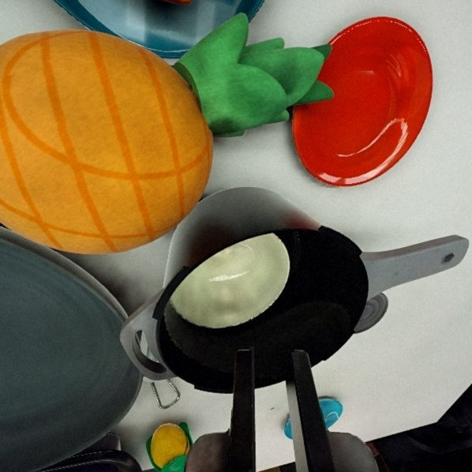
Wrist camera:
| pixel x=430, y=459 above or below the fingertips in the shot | Below |
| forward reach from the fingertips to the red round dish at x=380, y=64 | 13.6 centimeters |
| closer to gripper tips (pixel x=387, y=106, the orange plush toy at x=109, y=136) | The orange plush toy at x=109, y=136 |
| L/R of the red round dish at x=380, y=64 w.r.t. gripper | Right |
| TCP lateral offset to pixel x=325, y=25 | 3.6 centimeters right |
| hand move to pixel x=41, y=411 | 20.1 centimeters left, 14.9 centimeters down, 5.4 centimeters forward |
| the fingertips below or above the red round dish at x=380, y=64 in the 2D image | Below |
